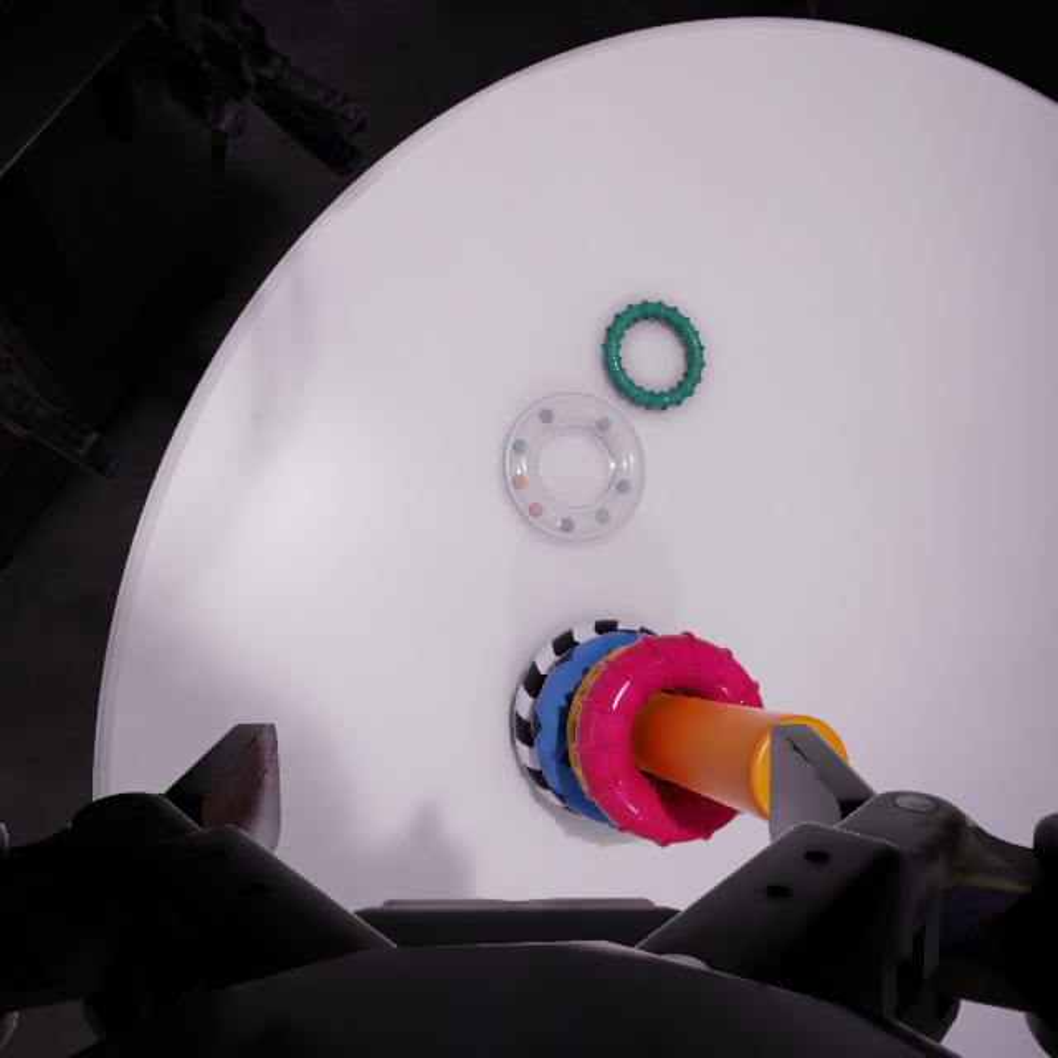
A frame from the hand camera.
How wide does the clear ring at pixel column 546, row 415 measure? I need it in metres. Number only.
0.081
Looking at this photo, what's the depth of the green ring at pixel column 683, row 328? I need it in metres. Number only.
0.532
